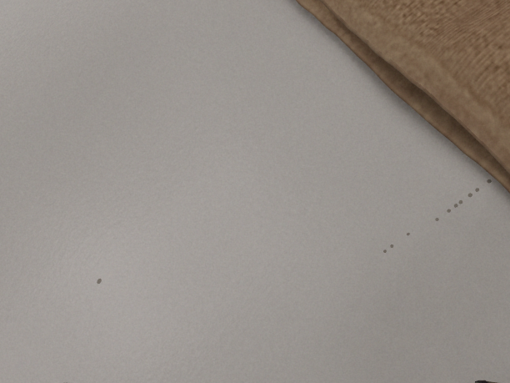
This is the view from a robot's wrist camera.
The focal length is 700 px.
<question>Please say distance from gripper finger tip until point (53, 84). (in m) Round it. Return JSON.</question>
<answer>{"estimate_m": 0.30}</answer>
<question>Does the TCP fall short of point (393, 197) after 0.062 m along its heading? Return JSON.</question>
<answer>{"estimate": true}</answer>
<question>Point (393, 197) - right of the hand or not? Return JSON.</question>
<answer>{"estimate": true}</answer>
